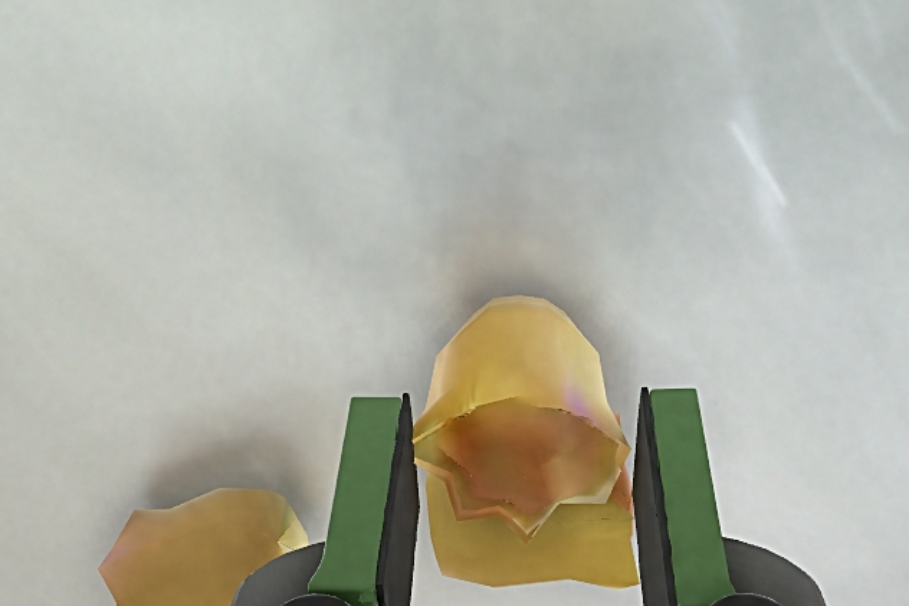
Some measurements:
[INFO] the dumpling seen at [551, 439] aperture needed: 0.035 m.
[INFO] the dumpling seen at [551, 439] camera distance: 0.139 m.
